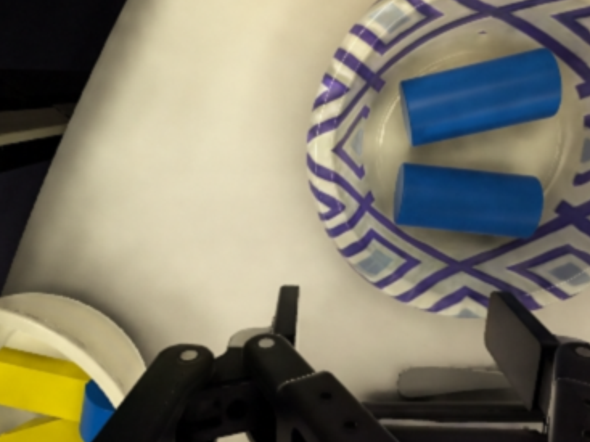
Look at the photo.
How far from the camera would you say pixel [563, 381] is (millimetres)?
Around 93 millimetres

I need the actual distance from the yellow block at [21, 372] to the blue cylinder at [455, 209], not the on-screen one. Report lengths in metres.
Around 0.252 metres

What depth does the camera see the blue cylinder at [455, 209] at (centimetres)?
Around 19.5 centimetres

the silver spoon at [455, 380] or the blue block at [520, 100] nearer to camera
The blue block

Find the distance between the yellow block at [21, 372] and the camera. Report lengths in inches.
Around 10.4 inches

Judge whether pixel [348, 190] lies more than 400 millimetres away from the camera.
No

